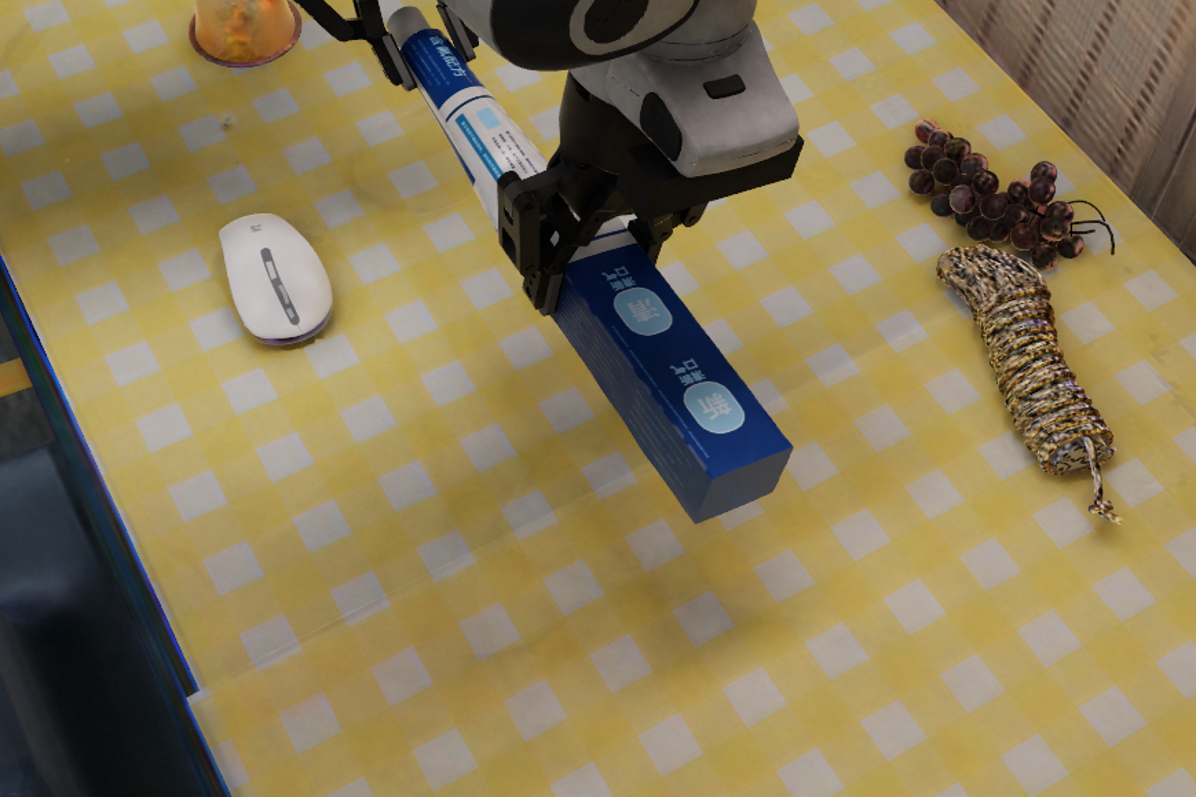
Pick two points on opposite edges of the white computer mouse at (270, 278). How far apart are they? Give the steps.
Actual size ≈ 5.9 cm
Endpoints: (231, 292), (320, 262)
Size in the image = √((320 − 231)² + (292 − 262)²) = 94 px
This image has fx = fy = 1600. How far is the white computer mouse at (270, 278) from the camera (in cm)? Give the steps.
Depth = focal length × actual size ÷ size in the image = 1600 × 5.9 ÷ 94 = 100.4 cm
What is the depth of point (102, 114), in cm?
113.0
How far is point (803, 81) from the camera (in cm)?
118.2
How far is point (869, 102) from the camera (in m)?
1.17
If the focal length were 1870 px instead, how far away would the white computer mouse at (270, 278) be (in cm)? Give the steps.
Depth = focal length × actual size ÷ size in the image = 1870 × 5.9 ÷ 94 = 117.4 cm
